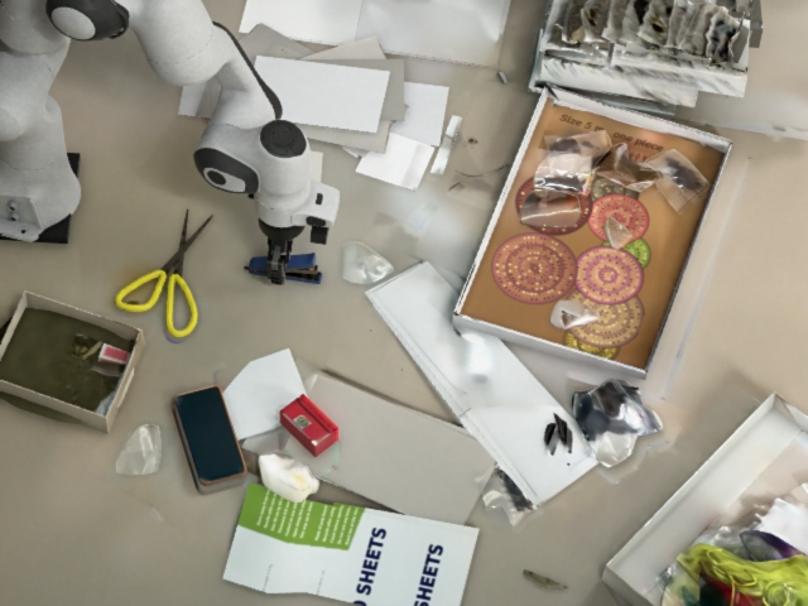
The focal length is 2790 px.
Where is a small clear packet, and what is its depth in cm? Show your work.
Position in the image: (511, 503)
Edge pixels: (488, 481), (522, 519)
Size in pixels = √((522 − 488)² + (519 − 481)²) = 51 px
Real size ≈ 8.3 cm
Distance = focal length × real size ÷ size in pixels = 2790 × 8.3 ÷ 51 = 454.1 cm
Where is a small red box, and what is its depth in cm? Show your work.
Position in the image: (317, 431)
Edge pixels: (287, 404), (330, 446)
Size in pixels = √((330 − 287)² + (446 − 404)²) = 60 px
Real size ≈ 9.4 cm
Distance = focal length × real size ÷ size in pixels = 2790 × 9.4 ÷ 60 = 437.1 cm
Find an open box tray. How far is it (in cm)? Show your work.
Position in the image: (515, 274)
Edge pixels: (500, 198), (686, 266)
Size in pixels = √((686 − 500)² + (266 − 198)²) = 198 px
Real size ≈ 32.8 cm
Distance = focal length × real size ÷ size in pixels = 2790 × 32.8 ÷ 198 = 462.2 cm
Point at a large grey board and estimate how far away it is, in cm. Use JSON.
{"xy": [371, 432], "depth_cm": 434.8}
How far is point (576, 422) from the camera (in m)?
4.374
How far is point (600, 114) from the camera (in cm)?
470.2
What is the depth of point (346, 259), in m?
4.528
